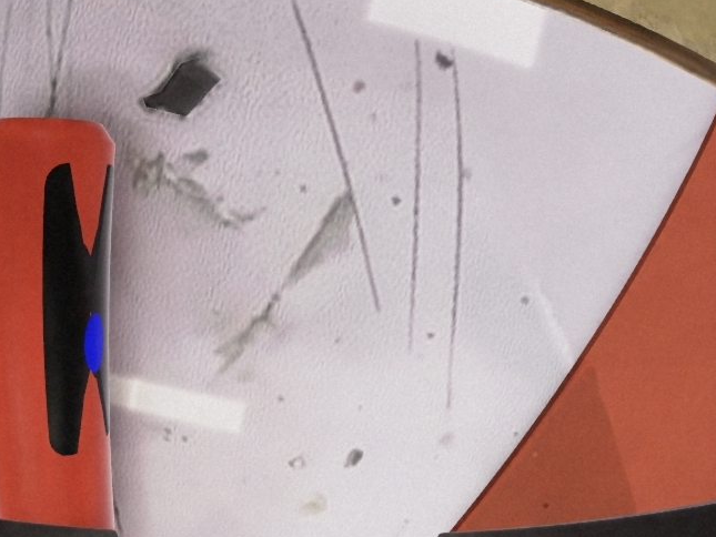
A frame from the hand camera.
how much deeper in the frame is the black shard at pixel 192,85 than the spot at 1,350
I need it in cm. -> 2.2 cm
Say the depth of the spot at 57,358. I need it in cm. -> 9.1 cm
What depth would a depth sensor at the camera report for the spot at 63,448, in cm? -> 9.4 cm
